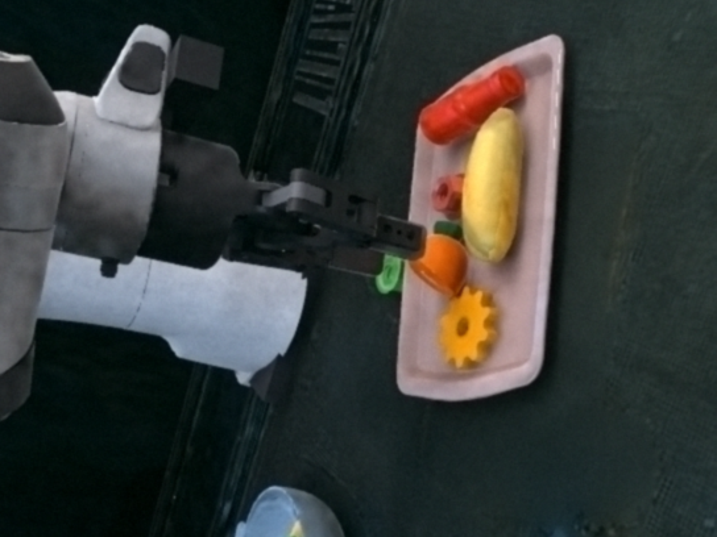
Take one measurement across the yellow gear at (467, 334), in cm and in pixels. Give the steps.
Actual size ≈ 5.4 cm
Edges: (464, 369), (473, 286)
Size in the image = sqrt((473 - 464)^2 + (369 - 286)^2) = 83 px
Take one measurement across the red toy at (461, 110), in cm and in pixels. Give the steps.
Actual size ≈ 7.8 cm
Edges: (424, 135), (520, 74)
Size in the image = sqrt((520 - 424)^2 + (135 - 74)^2) = 114 px
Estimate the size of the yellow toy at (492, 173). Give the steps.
Actual size ≈ 9.6 cm
Edges: (484, 261), (498, 109)
Size in the image = sqrt((498 - 484)^2 + (261 - 109)^2) = 153 px
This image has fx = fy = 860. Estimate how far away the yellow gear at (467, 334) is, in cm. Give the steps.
Depth = focal length * actual size / size in the image = 860 * 5.4 / 83 = 56.0 cm
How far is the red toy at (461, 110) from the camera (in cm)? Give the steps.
Depth = focal length * actual size / size in the image = 860 * 7.8 / 114 = 58.8 cm
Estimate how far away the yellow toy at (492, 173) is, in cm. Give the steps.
Depth = focal length * actual size / size in the image = 860 * 9.6 / 153 = 54.0 cm
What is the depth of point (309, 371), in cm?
77.2
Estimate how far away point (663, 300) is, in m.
0.429
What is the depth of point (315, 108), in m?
0.846
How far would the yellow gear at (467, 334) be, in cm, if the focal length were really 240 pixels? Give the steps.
Depth = focal length * actual size / size in the image = 240 * 5.4 / 83 = 15.6 cm
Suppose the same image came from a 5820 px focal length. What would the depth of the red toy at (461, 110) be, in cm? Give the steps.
Depth = focal length * actual size / size in the image = 5820 * 7.8 / 114 = 398.2 cm
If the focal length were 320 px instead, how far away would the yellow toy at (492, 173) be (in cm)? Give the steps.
Depth = focal length * actual size / size in the image = 320 * 9.6 / 153 = 20.1 cm
